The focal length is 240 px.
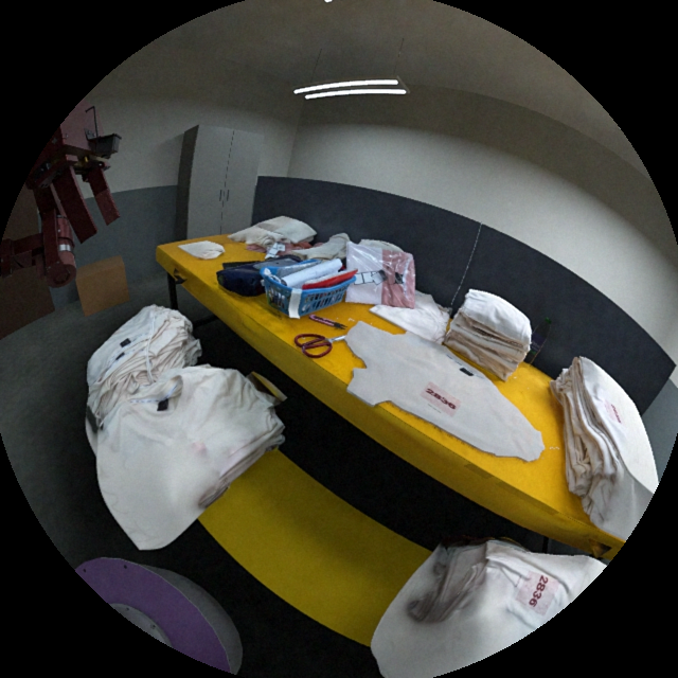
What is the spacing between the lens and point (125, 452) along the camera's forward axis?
390mm

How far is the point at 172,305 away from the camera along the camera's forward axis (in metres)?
1.243

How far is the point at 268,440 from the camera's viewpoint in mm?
606

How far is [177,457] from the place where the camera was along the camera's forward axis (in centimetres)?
43.6

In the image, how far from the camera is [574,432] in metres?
0.411

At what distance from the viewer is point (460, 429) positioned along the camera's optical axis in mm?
435

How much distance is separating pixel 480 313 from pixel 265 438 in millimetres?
710

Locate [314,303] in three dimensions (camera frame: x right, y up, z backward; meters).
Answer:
(-0.072, 0.103, -0.696)

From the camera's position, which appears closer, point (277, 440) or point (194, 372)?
point (194, 372)

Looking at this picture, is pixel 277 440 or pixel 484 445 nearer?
pixel 484 445

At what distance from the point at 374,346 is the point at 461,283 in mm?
554

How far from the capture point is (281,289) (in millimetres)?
638

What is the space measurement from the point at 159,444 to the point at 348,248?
2.821 feet

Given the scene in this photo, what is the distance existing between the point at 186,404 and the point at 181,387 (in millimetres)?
49

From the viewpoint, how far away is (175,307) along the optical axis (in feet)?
4.156

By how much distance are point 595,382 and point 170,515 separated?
1.221m

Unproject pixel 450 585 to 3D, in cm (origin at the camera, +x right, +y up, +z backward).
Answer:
(24.1, -53.1, -28.5)

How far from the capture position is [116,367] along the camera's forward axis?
1.666ft

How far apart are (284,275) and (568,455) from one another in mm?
967

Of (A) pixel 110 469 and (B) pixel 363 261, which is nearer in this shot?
(A) pixel 110 469

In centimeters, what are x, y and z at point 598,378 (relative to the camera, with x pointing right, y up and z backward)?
(84.9, -13.0, -45.7)
